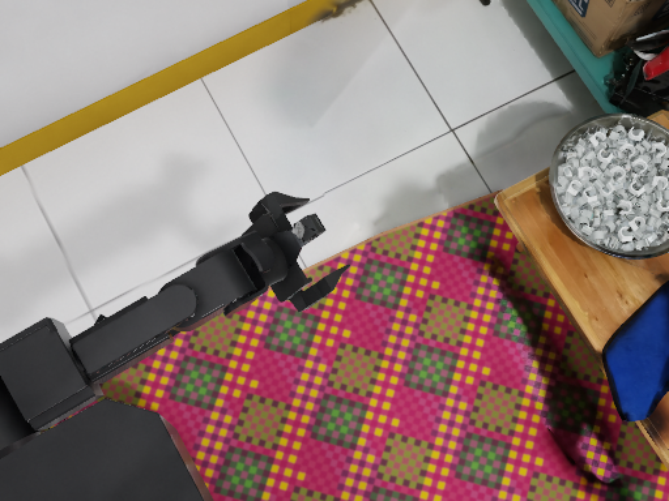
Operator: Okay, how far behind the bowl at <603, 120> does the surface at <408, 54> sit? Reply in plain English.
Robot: The surface at <408, 54> sits 0.43 m further back.
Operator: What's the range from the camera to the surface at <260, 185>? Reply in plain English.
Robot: It's about 1.85 m away.
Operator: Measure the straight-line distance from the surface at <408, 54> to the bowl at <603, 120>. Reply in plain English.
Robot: Around 0.55 m.
